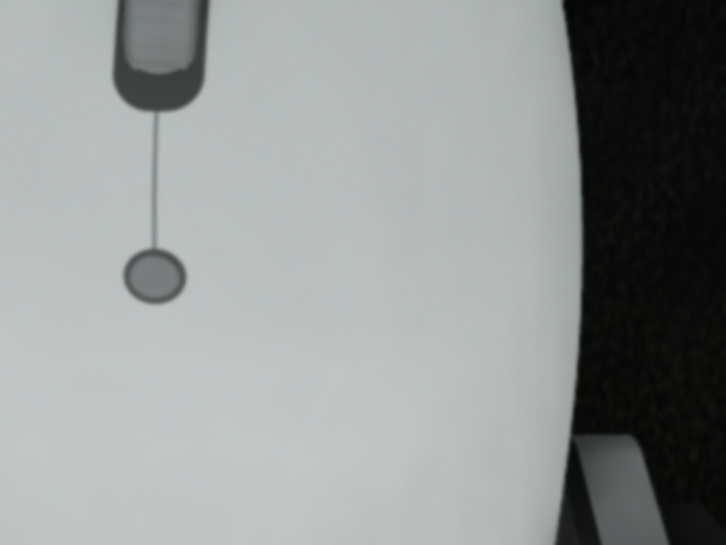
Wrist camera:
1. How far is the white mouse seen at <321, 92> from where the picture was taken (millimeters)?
101 mm
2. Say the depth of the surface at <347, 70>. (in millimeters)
101 mm
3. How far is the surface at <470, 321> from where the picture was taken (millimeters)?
99 mm
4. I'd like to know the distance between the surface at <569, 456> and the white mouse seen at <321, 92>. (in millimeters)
35 mm
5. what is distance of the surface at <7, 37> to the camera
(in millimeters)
100 mm
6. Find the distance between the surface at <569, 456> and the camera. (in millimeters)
113 mm
